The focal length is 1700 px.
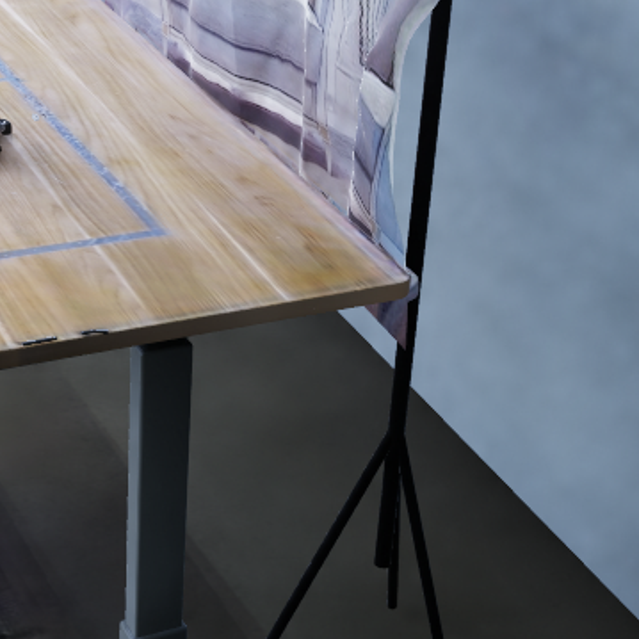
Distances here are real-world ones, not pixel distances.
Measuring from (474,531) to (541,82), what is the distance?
83.7cm

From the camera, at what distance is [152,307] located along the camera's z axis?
6.640 ft

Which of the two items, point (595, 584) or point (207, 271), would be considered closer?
point (207, 271)

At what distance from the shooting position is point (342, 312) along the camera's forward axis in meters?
3.876

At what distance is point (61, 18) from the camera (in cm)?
292.1

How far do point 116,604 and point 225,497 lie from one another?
0.378m

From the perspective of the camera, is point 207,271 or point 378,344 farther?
point 378,344

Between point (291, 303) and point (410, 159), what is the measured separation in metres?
1.492

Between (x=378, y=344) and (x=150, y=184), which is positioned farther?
(x=378, y=344)

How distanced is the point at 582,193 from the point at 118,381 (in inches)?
44.03

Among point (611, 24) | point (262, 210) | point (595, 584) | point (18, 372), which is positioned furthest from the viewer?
point (18, 372)

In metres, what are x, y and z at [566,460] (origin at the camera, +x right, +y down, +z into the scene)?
(0.454, 0.258, 3.111)

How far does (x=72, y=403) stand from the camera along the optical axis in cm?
346.6

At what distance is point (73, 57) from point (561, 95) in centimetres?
85.8

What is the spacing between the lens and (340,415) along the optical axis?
3496 mm

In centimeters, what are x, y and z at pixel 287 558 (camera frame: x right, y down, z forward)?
(-5.8, 42.9, 305.4)

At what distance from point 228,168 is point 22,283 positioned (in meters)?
0.454

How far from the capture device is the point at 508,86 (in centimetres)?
313.7

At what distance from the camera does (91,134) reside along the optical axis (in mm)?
2478

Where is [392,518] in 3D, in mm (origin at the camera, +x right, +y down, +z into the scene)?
(110, 300, 2557)

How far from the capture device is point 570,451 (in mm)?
3096

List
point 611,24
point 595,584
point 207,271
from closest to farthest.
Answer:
1. point 207,271
2. point 611,24
3. point 595,584

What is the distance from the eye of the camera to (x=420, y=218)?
2318 millimetres
